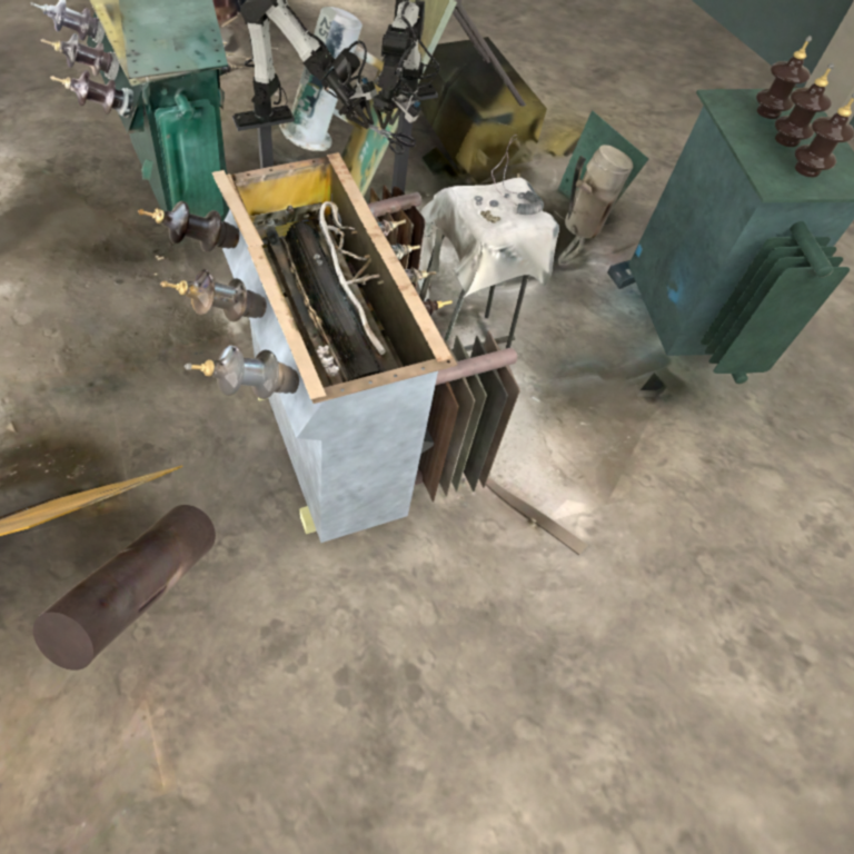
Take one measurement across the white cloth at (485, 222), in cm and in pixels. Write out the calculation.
Actual span: about 37.6 cm
Edge pixels: (481, 185), (493, 284)
Span in pixels = sqrt((493 - 481)^2 + (284 - 185)^2) = 100 px
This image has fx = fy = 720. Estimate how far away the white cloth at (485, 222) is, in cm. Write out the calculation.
Distance = focal length * actual span / span in pixels = 720 * 37.6 / 100 = 270.7 cm
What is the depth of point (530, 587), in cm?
259.4
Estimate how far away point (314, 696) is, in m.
2.340
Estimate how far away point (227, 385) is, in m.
1.866
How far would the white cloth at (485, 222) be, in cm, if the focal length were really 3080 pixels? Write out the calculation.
Distance = focal length * actual span / span in pixels = 3080 * 37.6 / 100 = 1158.1 cm
